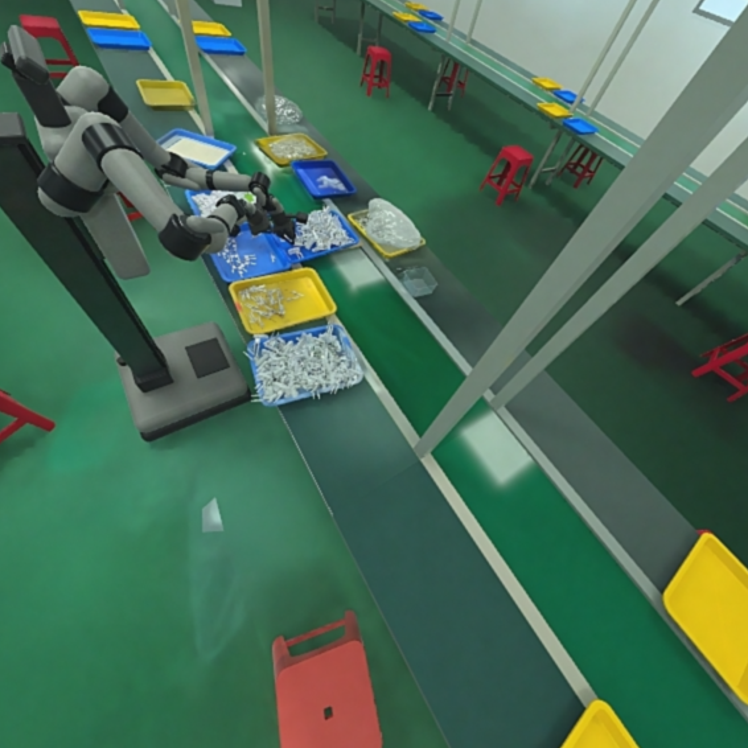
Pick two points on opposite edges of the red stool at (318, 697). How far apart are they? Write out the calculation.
True size: about 25.1 cm
Edge pixels: (276, 702), (372, 693)
Apparent size = sqrt((372 - 276)^2 + (702 - 693)^2) = 96 px
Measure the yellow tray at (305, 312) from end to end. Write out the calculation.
True size: about 32.7 cm
Edge pixels: (238, 310), (325, 287)
Apparent size = sqrt((325 - 238)^2 + (310 - 287)^2) = 90 px
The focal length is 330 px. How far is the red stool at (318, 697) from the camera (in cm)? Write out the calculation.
Distance = focal length * true size / apparent size = 330 * 25.1 / 96 = 86.3 cm
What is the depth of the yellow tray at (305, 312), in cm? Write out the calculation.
Distance = focal length * true size / apparent size = 330 * 32.7 / 90 = 119.9 cm
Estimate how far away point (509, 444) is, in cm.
111.3
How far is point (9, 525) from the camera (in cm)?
129.3
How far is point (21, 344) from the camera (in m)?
1.70
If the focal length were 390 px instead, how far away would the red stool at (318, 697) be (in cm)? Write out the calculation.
Distance = focal length * true size / apparent size = 390 * 25.1 / 96 = 102.0 cm
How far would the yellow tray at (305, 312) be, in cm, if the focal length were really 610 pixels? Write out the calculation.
Distance = focal length * true size / apparent size = 610 * 32.7 / 90 = 221.6 cm
